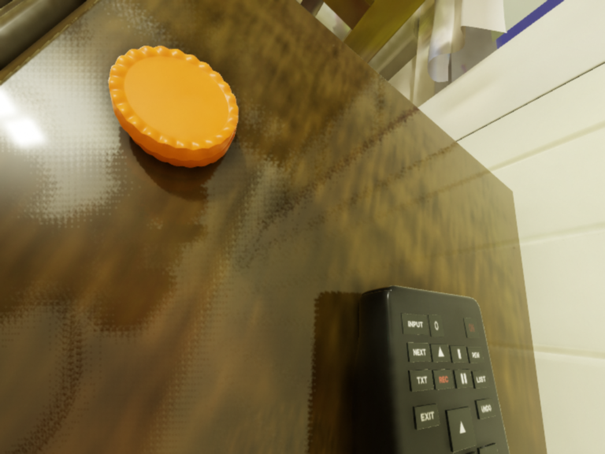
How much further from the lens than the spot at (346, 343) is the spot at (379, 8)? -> Roughly 40.6 cm.
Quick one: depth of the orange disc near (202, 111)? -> That's 7.2 cm.
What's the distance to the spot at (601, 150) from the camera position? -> It's 18.8 cm away.
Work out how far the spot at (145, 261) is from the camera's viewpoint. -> It's about 6.7 cm away.
